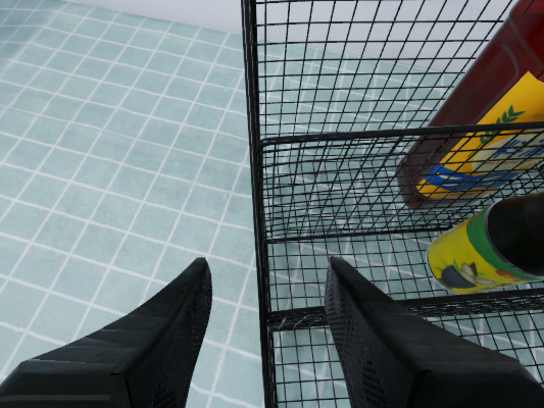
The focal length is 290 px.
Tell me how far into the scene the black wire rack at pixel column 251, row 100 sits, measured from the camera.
137 mm

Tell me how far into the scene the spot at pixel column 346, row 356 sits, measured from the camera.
93 mm

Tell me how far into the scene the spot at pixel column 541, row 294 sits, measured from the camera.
150 mm

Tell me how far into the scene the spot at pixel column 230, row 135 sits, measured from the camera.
379 mm

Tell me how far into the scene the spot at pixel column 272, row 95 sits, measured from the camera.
409 mm

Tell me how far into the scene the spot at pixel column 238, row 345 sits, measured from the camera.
278 mm

